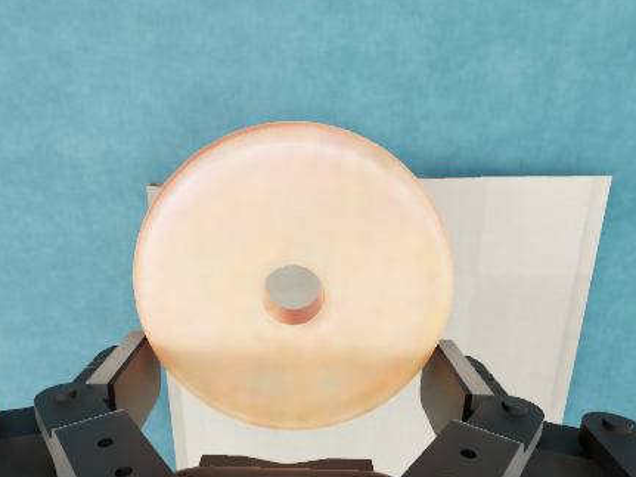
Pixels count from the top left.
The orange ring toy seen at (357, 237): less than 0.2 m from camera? Yes.
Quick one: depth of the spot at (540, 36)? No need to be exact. 23 cm.
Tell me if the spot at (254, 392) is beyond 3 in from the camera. Yes.
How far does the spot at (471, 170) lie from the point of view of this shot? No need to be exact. 24 cm.
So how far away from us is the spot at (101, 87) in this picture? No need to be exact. 23 cm.
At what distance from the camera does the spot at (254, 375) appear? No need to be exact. 13 cm.
